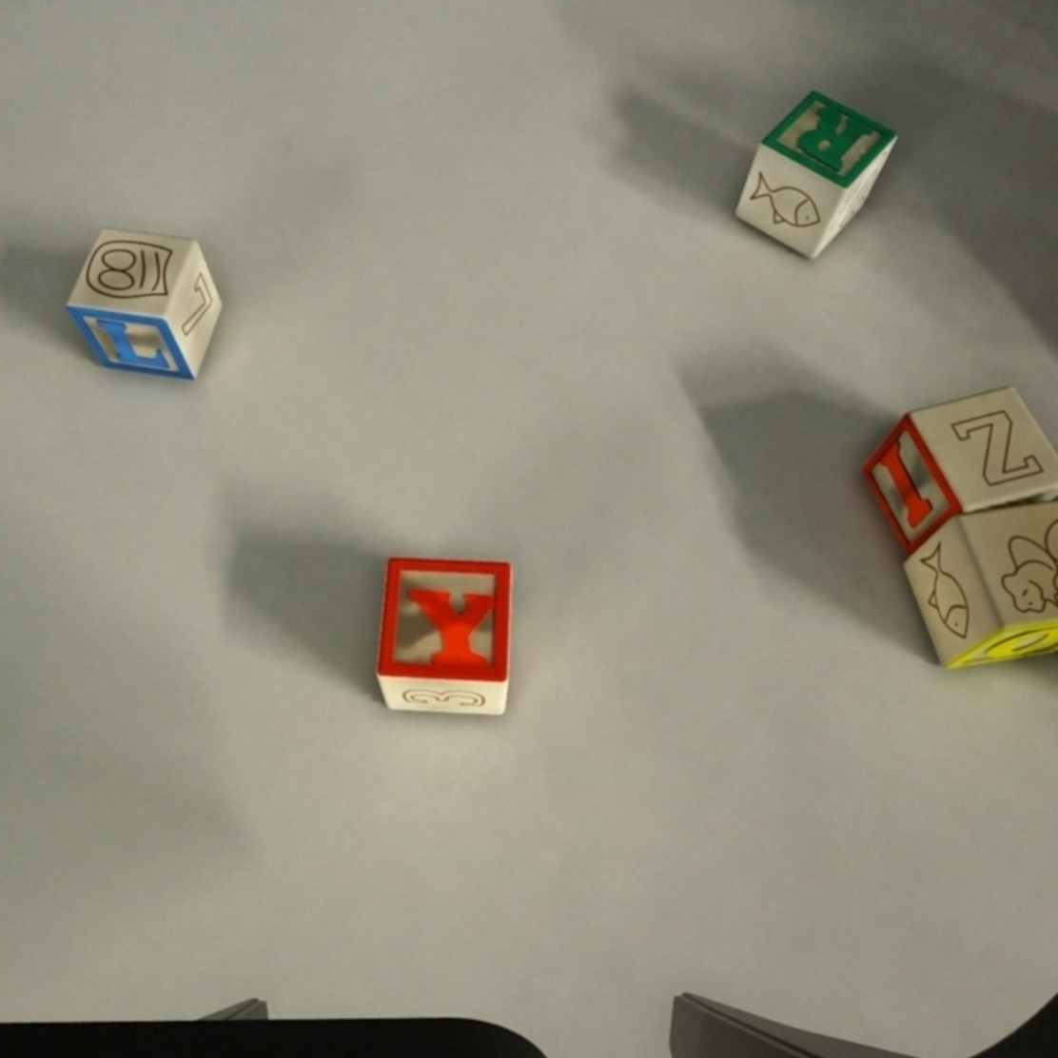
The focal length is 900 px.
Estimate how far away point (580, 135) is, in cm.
31.7
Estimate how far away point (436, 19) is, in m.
0.344
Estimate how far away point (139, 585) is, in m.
0.249
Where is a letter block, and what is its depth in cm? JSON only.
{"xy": [122, 306], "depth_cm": 25.1}
